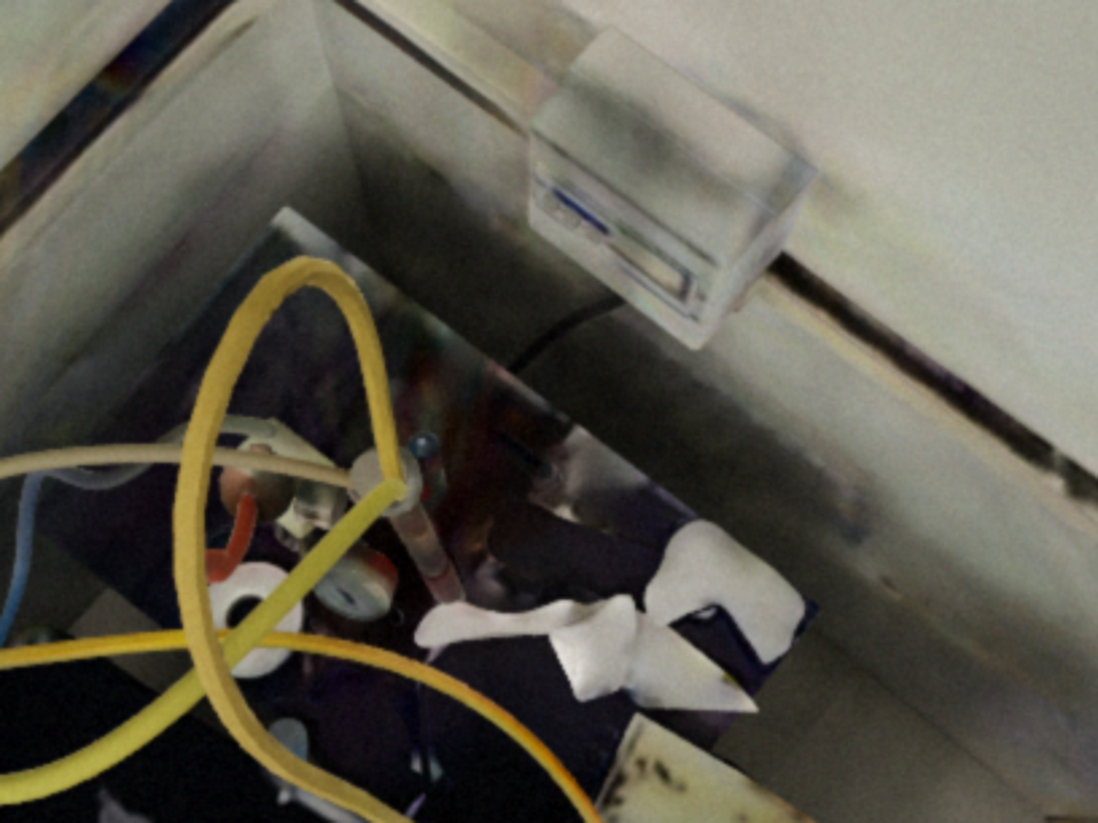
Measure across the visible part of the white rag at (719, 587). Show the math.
Real span ≈ 12.0 cm
Opposite edges: (662, 564), (799, 621)
Apparent span = √((799 - 662)² + (621 - 564)²) = 148 px
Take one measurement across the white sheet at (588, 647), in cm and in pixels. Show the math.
Real span ≈ 8.2 cm
Opposite edges: (584, 701), (592, 602)
Apparent span = √((592 - 584)² + (701 - 602)²) = 99 px
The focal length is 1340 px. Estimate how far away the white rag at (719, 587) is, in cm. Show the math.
Distance from the camera = focal length · real span / apparent span = 1340 · 12.0 / 148 = 108.6 cm
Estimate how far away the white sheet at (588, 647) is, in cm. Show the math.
Distance from the camera = focal length · real span / apparent span = 1340 · 8.2 / 99 = 111.0 cm
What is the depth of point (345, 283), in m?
0.485
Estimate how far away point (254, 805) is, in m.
1.052
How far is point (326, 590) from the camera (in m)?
0.990
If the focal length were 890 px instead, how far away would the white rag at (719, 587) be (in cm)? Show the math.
Distance from the camera = focal length · real span / apparent span = 890 · 12.0 / 148 = 72.2 cm
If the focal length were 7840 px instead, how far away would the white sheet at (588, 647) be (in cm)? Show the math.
Distance from the camera = focal length · real span / apparent span = 7840 · 8.2 / 99 = 649.4 cm
